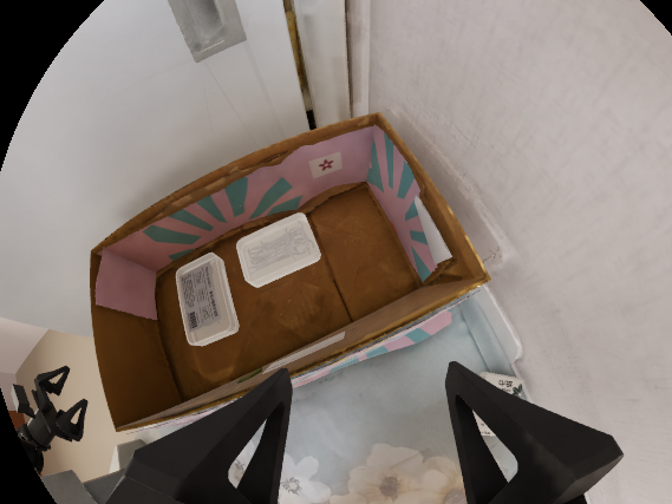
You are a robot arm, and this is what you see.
**Question:** What is the forward (approach-axis) distance from the jaw tips to the point at (442, 235)? Tell me briefly.
**Answer:** Around 104 mm forward.

**Question:** Which way must you shift to be aligned with the translucent plastic case at (295, 242): left or right? Tell me briefly.
**Answer:** left

**Question:** Is the point at (350, 128) on the gripper's line, within 50 mm? Yes or no?
**Answer:** No

**Question:** Estimate the left/right move needed to align the gripper with the translucent floss pick box at (195, 287). Tell me briefly.
**Answer:** Best guess: 179 mm to the left.

**Question:** how much do we shift the wrist sideways to center the fingers on the point at (230, 364)
Tell me briefly.
**Answer:** Estimate: 140 mm to the left.

